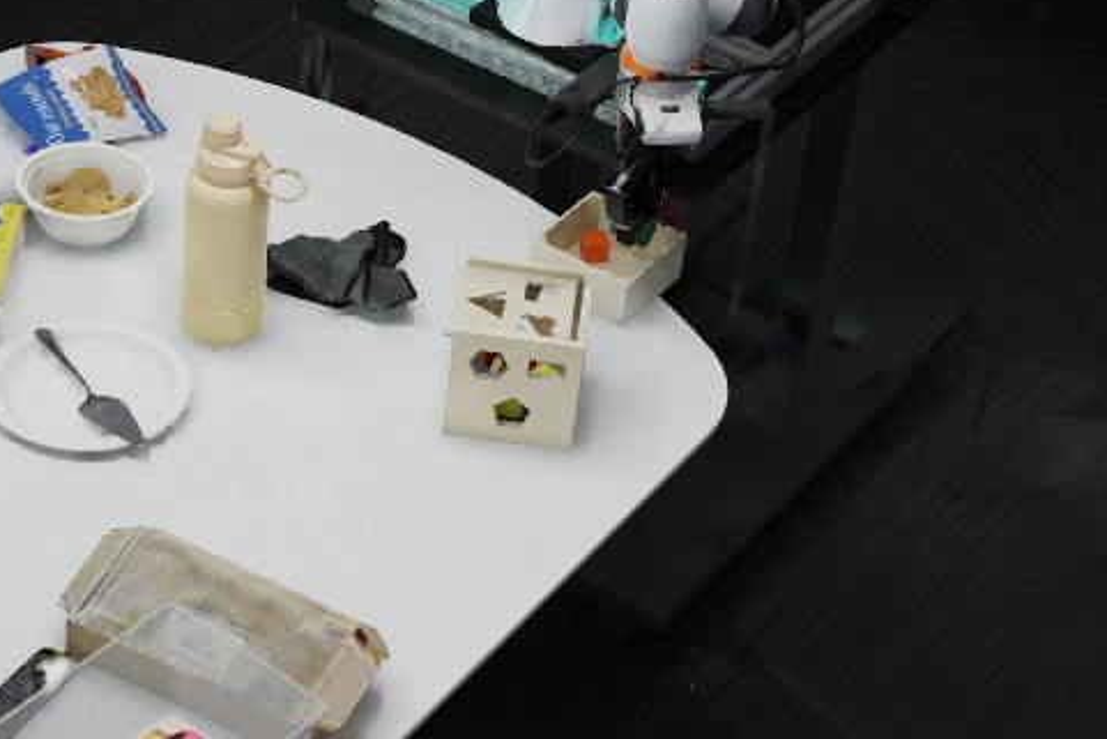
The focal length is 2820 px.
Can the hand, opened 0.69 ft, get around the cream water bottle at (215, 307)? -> Yes.
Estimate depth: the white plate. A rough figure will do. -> The z-distance from the camera to the white plate is 10 ft.
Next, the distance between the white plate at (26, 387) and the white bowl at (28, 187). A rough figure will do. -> The 3D distance between the white plate at (26, 387) and the white bowl at (28, 187) comes to 1 ft.
